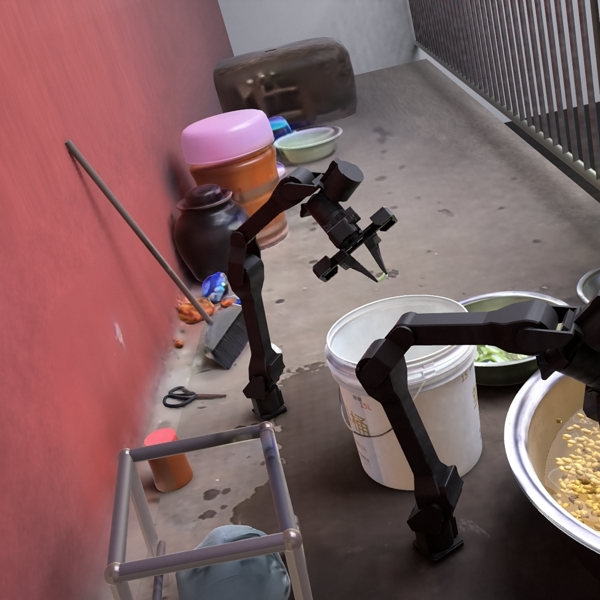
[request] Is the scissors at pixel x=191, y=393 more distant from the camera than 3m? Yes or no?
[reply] no
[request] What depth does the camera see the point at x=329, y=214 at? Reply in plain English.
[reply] It's about 1.50m away.
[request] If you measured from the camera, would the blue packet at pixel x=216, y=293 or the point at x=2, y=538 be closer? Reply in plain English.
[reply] It looks like the point at x=2, y=538 is nearer.
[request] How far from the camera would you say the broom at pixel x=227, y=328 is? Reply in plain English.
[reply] It's roughly 2.20m from the lens.
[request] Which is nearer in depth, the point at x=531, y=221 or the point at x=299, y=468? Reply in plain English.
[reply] The nearer one is the point at x=299, y=468.
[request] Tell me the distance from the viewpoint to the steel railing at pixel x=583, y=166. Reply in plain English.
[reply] About 2.49m from the camera.
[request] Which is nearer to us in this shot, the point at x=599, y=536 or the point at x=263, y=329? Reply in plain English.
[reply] The point at x=599, y=536, by the look of it.
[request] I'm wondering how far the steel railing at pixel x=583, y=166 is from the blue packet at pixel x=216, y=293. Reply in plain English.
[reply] Estimated: 1.25m.
